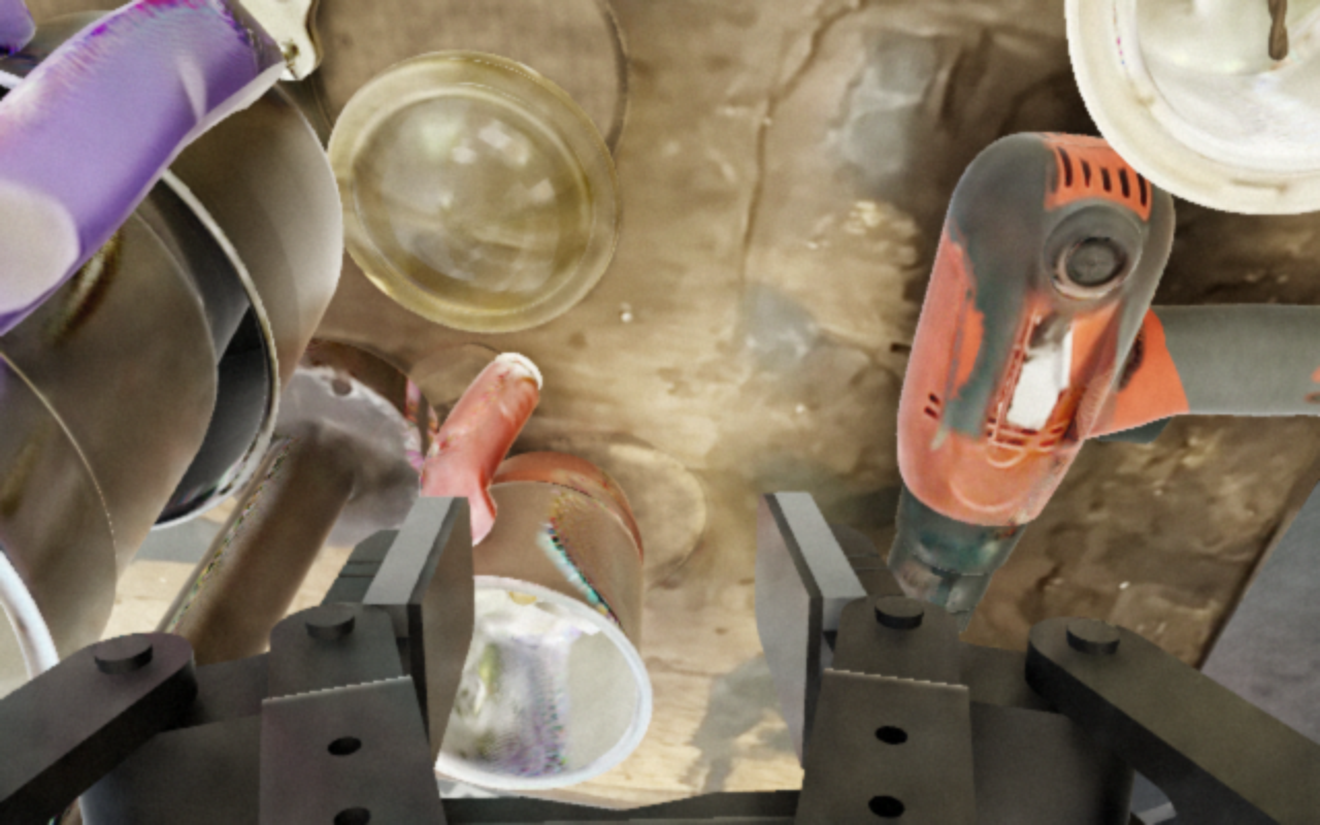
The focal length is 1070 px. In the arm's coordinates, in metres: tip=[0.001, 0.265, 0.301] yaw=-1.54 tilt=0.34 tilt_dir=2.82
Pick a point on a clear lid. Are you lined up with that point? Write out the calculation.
Clear lid: pixel (512, 211)
Going straight down, the gripper lands at: (703, 53)
Offset right in the image ≈ -0.065 m
Offset up in the image ≈ -0.052 m
Image right, in the arm's axes = (cos(yaw), sin(yaw)) = (cos(-1.54), sin(-1.54)) = (0.031, -1.000)
Image up, in the arm's axes = (-sin(yaw), cos(yaw)) = (1.000, 0.031)
Move = offset right × image right + offset up × image up = -0.065 × (0.031, -1.000) + (-0.052) × (1.000, 0.031) = (-0.054, 0.063) m
Goal = tip + move = (0.001, 0.265) + (-0.054, 0.063) = (-0.053, 0.328) m
Distance to move = √((-0.054)² + 0.063²) = 0.083 m
Lined up (within 0.02 m)? 0.083 ≥ 0.02, so no
